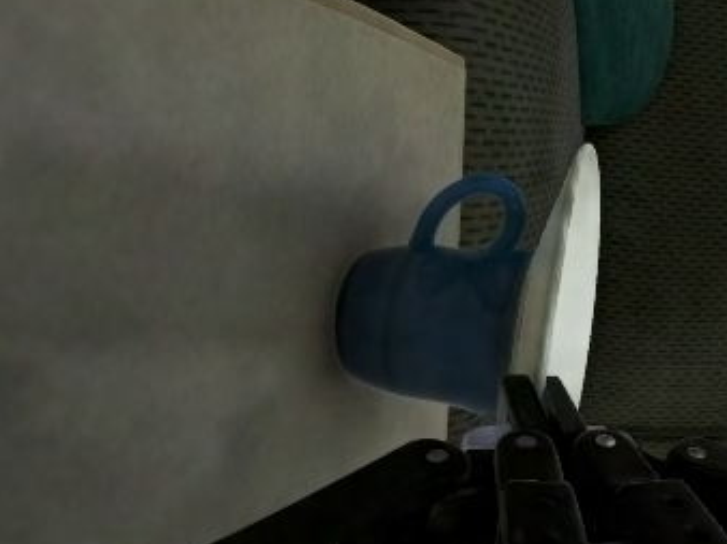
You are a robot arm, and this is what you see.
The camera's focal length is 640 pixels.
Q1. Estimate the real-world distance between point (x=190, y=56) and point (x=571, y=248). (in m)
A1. 0.161 m

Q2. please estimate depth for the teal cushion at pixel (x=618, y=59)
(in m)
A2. 0.700 m

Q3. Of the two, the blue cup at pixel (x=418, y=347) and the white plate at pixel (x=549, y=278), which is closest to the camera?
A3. The white plate

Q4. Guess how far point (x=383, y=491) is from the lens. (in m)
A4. 0.104 m

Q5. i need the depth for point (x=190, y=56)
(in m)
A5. 0.150 m

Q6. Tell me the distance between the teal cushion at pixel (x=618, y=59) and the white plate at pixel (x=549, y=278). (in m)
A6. 0.656 m

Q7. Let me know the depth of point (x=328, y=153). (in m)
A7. 0.217 m

